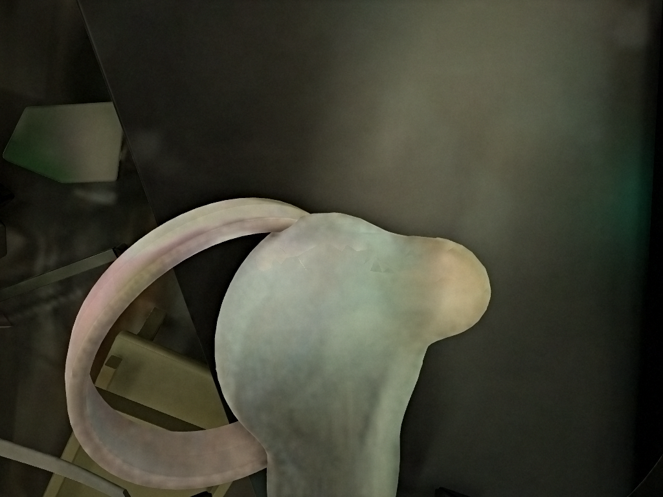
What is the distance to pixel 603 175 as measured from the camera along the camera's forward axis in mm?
124

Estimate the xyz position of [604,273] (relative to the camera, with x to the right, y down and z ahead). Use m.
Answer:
(0.086, 0.008, 0.134)

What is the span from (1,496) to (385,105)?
4.785ft

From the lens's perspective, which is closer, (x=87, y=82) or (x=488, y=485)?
(x=488, y=485)

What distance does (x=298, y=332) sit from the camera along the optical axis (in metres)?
0.088

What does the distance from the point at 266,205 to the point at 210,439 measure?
0.073 m

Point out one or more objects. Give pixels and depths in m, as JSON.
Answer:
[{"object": "hand controller", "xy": [336, 419], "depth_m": 0.093}]

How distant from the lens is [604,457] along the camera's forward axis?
160 mm

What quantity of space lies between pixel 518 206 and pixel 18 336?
1.124 metres

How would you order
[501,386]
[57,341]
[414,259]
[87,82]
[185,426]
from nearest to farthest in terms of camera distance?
[414,259], [501,386], [185,426], [87,82], [57,341]

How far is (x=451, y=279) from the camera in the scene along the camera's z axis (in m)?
0.086

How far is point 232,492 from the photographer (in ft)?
3.669

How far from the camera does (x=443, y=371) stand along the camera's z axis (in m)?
0.144

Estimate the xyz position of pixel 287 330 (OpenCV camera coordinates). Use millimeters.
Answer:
(-9, 17, 88)

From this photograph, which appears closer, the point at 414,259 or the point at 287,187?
the point at 414,259

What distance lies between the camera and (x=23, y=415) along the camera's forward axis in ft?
3.308

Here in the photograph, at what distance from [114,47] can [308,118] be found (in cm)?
5.2

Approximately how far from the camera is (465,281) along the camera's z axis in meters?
0.086
